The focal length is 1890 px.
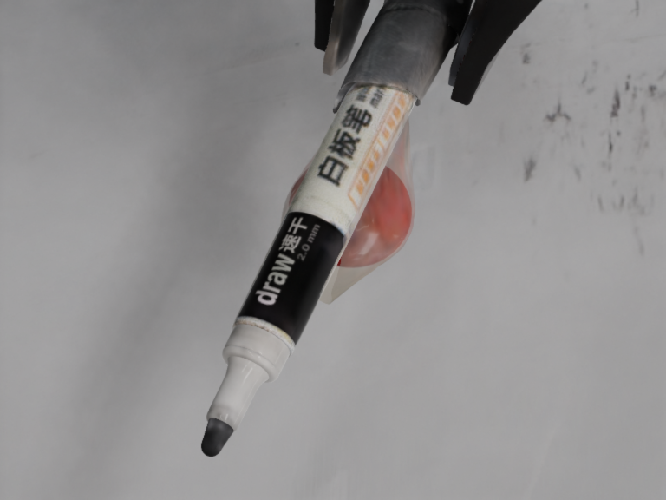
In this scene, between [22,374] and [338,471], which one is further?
[22,374]

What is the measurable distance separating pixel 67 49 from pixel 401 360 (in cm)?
16.8

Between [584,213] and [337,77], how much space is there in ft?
0.303

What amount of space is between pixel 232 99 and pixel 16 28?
0.087m

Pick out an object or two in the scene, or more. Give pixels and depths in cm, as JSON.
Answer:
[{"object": "whiteboard marker", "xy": [376, 202], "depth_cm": 42.6}]

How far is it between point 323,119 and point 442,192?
0.156 ft

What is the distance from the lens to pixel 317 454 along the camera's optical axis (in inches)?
19.40

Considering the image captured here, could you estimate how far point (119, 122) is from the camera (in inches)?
22.58

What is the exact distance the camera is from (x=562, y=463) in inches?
18.54

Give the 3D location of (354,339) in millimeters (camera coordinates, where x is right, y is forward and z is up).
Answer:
(6, 508, -24)

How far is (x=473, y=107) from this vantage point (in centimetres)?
53.8

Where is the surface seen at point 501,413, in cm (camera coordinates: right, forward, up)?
(4.3, 48.3, -4.2)

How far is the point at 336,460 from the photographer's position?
49.0 cm

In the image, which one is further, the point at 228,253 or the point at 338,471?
the point at 228,253

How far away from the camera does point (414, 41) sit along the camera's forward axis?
0.434 m

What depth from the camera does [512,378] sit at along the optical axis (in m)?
0.488

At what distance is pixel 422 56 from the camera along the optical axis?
43.5 centimetres
